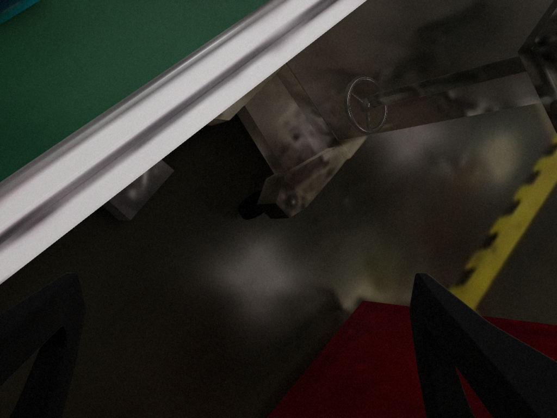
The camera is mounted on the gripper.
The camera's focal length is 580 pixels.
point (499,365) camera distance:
0.1 metres.
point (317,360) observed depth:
1.5 metres.
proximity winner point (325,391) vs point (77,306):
Point (77,306).
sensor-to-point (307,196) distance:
1.3 metres.
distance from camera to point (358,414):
1.2 metres.
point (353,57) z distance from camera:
1.1 metres.
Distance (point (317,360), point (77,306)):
1.4 metres.
